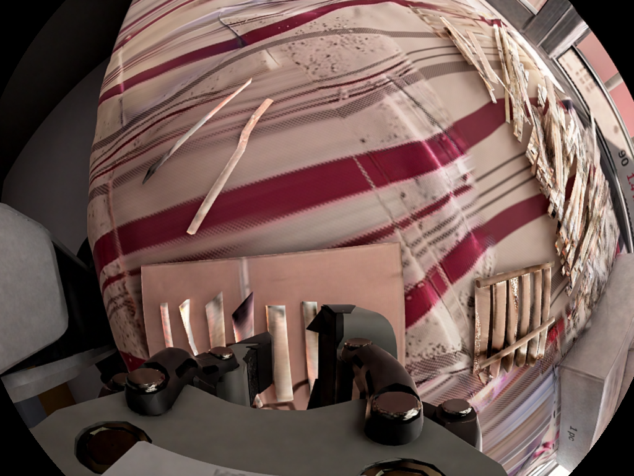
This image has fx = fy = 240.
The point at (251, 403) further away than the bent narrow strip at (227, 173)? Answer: Nope.
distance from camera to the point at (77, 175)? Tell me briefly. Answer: Roughly 0.945 meters from the viewpoint.
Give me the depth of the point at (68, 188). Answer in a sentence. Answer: It's roughly 0.938 meters from the lens.
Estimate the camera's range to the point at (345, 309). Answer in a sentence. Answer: The depth is 0.083 meters.
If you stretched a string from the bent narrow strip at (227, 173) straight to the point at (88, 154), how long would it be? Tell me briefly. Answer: Around 1.691 meters, point to point.
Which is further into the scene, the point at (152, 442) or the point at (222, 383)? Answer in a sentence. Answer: The point at (222, 383) lies farther out.
